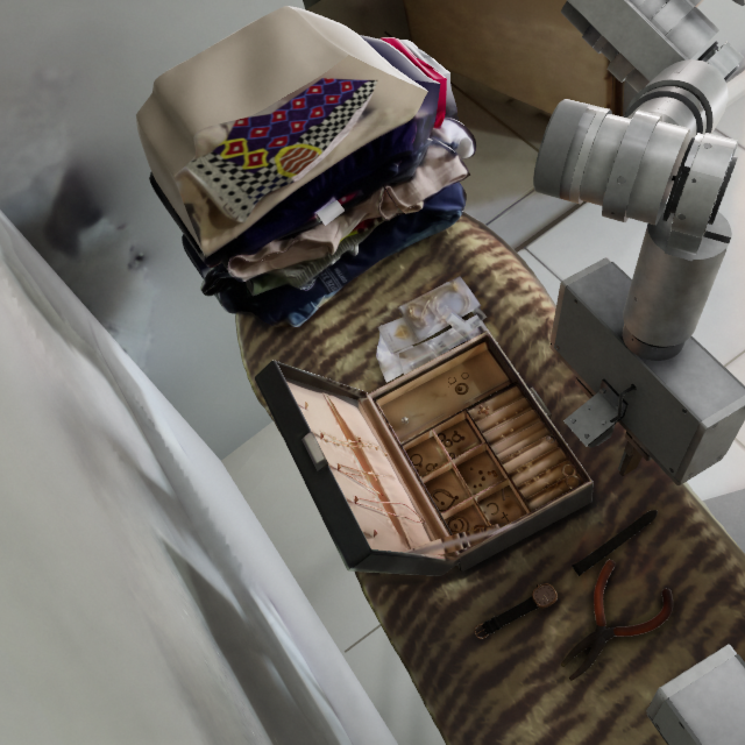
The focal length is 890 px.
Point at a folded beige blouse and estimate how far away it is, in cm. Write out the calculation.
Position in the image: (271, 256)
Opposite edges: (236, 280), (457, 154)
Apparent size = √((457 − 236)² + (280 − 154)²) = 254 px
True size ≈ 29.6 cm
Depth = focal length × true size ÷ apparent size = 890 × 29.6 ÷ 254 = 103.7 cm
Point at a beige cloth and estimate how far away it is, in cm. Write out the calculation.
Position in the image: (210, 149)
Opposite edges: (158, 183), (366, 42)
Apparent size = √((366 − 158)² + (183 − 42)²) = 251 px
True size ≈ 27.2 cm
Depth = focal length × true size ÷ apparent size = 890 × 27.2 ÷ 251 = 96.4 cm
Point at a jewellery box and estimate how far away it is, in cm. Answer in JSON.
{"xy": [355, 510], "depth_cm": 77.0}
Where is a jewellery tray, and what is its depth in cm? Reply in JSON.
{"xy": [508, 444], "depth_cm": 88.2}
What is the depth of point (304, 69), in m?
0.910
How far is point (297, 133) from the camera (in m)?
0.891
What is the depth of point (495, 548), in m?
0.865
